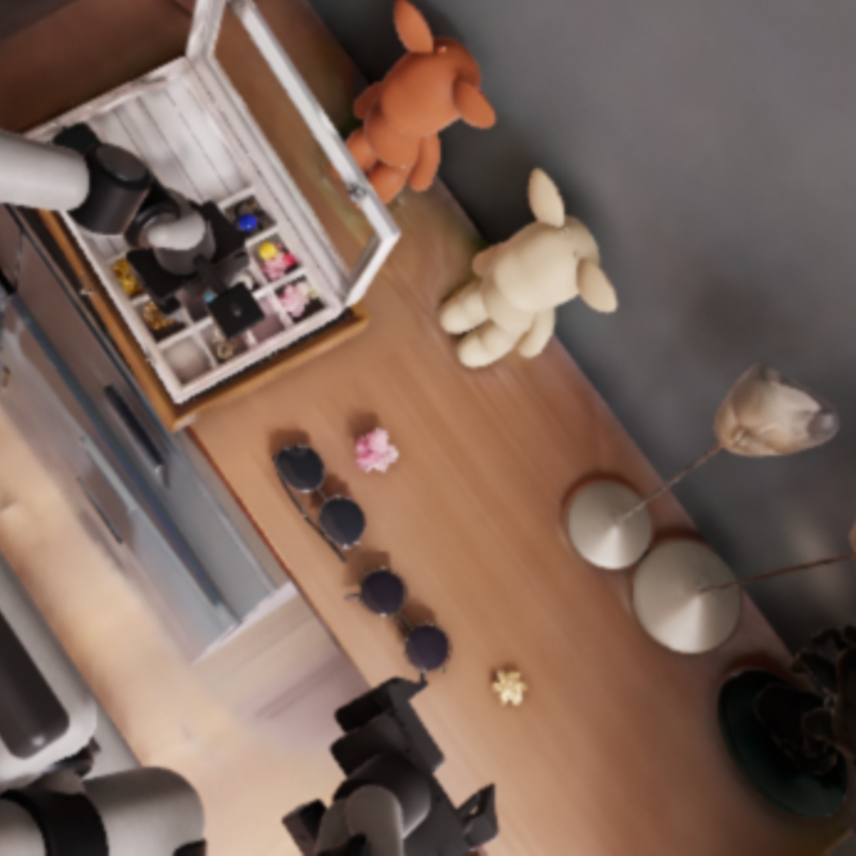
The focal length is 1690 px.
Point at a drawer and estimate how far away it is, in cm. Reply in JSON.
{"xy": [196, 592], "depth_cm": 201.0}
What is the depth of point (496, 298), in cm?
171.0
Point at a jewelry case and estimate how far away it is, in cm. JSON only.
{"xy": [258, 107], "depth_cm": 172.2}
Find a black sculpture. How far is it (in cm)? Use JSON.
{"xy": [755, 711], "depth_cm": 174.3}
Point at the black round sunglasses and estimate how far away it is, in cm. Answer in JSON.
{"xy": [431, 642], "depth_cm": 171.1}
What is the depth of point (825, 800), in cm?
172.8
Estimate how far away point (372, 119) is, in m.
1.749
